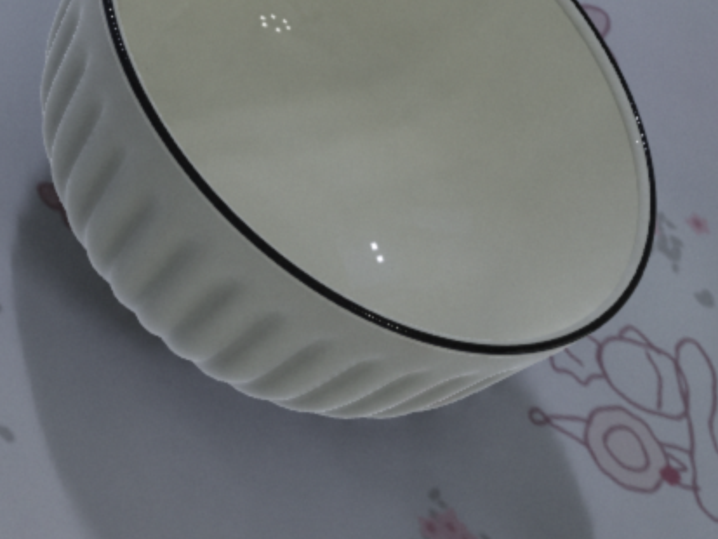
Give me the depth of the white ribbed bowl at [287, 39]. Reply in plain English. -> Maybe 1.26 meters.
How far does the point at [569, 270] lie from the point of view of this shot? Reply in plain English. -> It's 1.23 meters away.
distance from camera to the point at [192, 174]? Reply in plain English. -> Looks like 1.16 meters.
Measure how far the point at [192, 174] and the white ribbed bowl at [287, 39] are from each other. Reply in plain English. -> Roughly 0.11 meters in a straight line.
How much distance separates the camera from the point at [395, 93]? Reply in plain English. -> Estimated at 1.26 meters.
How far is the point at [531, 214] from me, looking through this camera? Reply in plain English. -> Roughly 1.25 meters from the viewpoint.
I'd like the distance from the camera to the point at [543, 341]. Reply in plain English. -> Looks like 1.19 meters.
